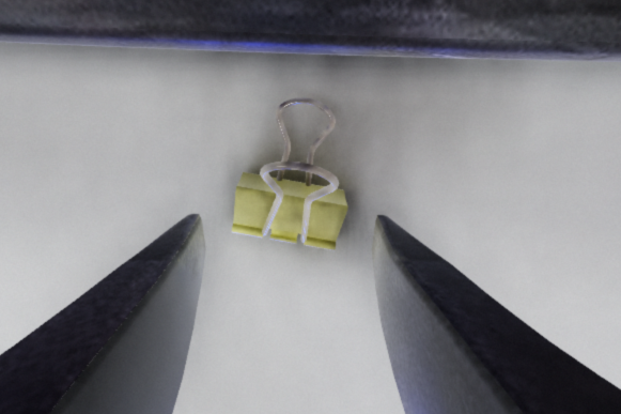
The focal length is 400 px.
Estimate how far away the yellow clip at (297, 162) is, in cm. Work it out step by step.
Physical span ≈ 3.6 cm
Endpoints: (284, 241), (309, 98)
Span in pixels = √((309 − 284)² + (241 − 98)²) = 145 px
Distance = focal length × physical span ÷ span in pixels = 400 × 3.6 ÷ 145 = 9.9 cm
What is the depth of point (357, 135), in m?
0.10
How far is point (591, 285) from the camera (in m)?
0.10
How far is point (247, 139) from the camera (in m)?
0.10
